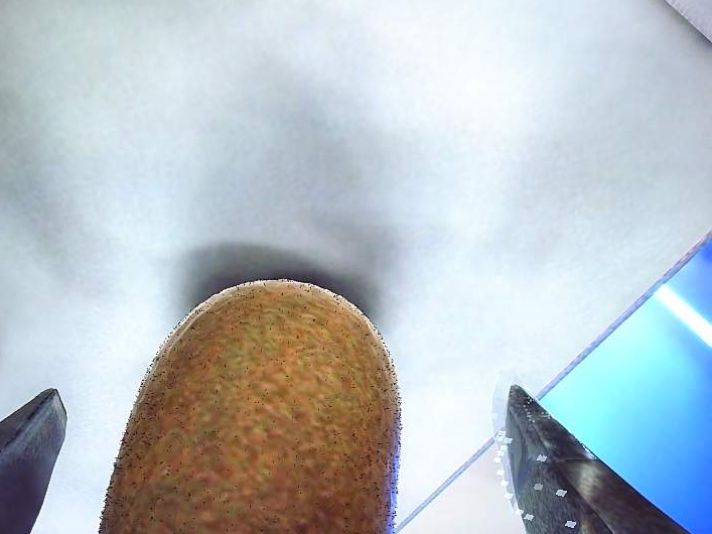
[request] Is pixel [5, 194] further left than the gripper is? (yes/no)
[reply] yes
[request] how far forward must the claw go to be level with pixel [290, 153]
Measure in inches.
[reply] 0.7 inches
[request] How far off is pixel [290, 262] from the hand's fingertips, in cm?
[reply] 3.0 centimetres
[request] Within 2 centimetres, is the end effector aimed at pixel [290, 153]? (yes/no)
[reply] no
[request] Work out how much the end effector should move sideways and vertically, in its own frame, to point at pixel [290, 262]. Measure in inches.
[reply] 0.1 inches right, 0.9 inches up
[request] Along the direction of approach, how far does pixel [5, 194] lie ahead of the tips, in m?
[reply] 0.017 metres
